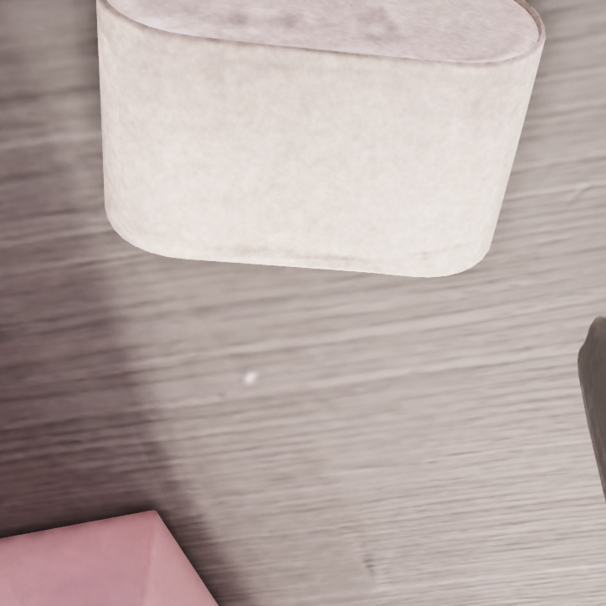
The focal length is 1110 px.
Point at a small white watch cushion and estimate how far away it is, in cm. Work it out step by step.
Location: (421, 148)
Opposite edges: (100, 92), (519, 137)
Apparent size = √((519 - 100)² + (137 - 92)²) = 421 px
Actual size ≈ 6.8 cm
Depth = focal length · actual size / apparent size = 1110 · 6.8 / 421 = 17.9 cm
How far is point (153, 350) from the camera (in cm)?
25.2
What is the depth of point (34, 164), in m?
0.22
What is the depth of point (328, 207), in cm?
18.5
